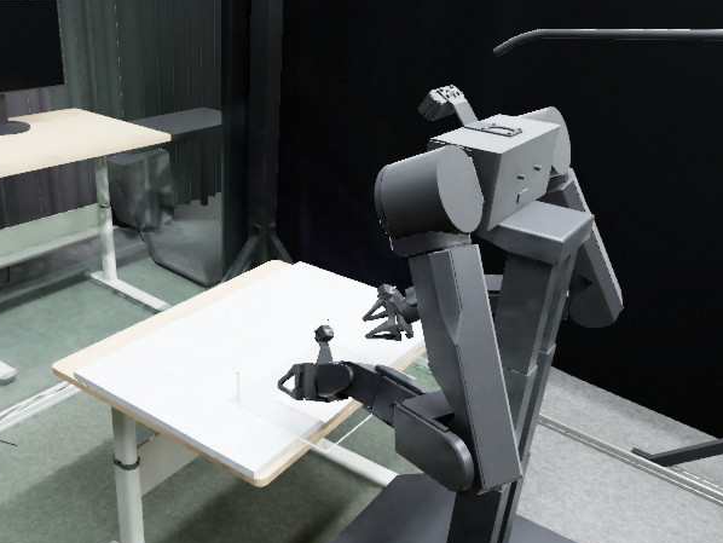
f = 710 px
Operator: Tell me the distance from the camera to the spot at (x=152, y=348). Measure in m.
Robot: 1.59 m.
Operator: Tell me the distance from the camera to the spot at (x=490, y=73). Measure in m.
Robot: 2.44 m.
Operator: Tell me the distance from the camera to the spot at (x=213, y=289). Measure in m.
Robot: 1.94 m.
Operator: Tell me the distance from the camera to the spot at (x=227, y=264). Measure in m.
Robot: 3.15 m.
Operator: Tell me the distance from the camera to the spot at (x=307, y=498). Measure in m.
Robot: 2.04 m.
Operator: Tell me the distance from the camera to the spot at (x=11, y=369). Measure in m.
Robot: 2.41 m.
